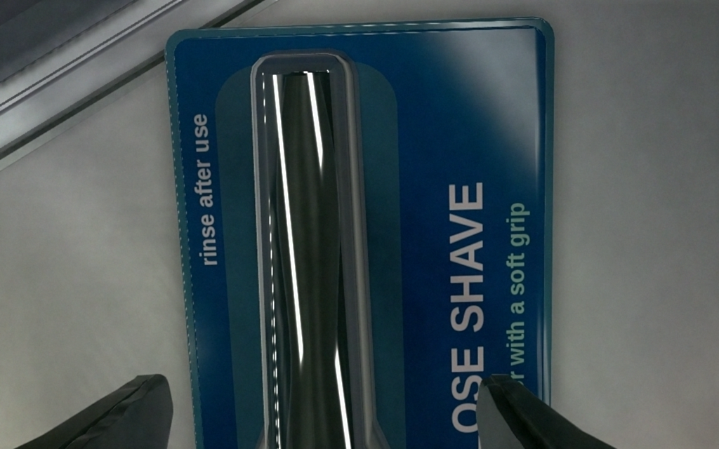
Aligning the TCP with the spot at pixel (39, 48) requires a shift to the left.
The side offset from the fingertips to the spot at pixel (550, 127) works out to 6.1 centimetres right.
To grasp the spot at pixel (542, 146), the jaws have to slide right.
